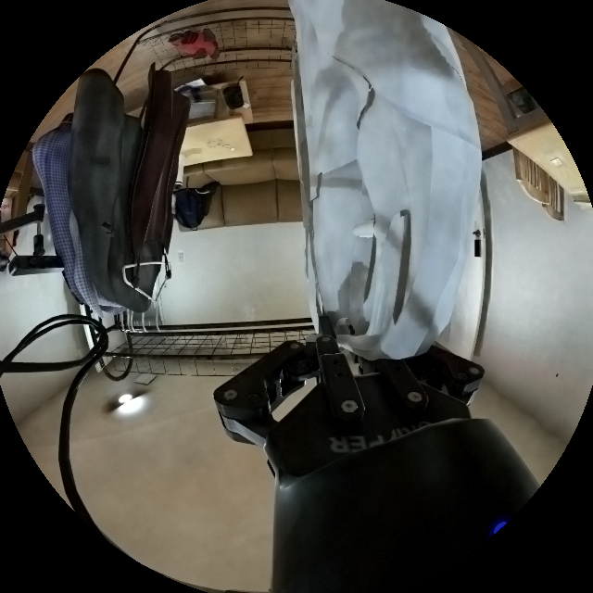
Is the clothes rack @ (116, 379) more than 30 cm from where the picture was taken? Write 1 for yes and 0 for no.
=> 1
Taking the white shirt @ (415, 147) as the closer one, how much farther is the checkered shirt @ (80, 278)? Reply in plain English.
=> The checkered shirt @ (80, 278) is farther from the camera than the white shirt @ (415, 147) by 27.2 cm.
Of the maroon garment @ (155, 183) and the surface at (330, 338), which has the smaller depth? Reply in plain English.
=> In the comparison between the maroon garment @ (155, 183) and the surface at (330, 338), the closer to the camera is the surface at (330, 338).
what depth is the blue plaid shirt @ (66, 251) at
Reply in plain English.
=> In camera coordinates, the blue plaid shirt @ (66, 251) has a depth of 26.8 cm.
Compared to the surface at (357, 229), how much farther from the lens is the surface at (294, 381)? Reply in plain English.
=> The range offset of the surface at (294, 381) beyond the surface at (357, 229) is 2.3 cm.
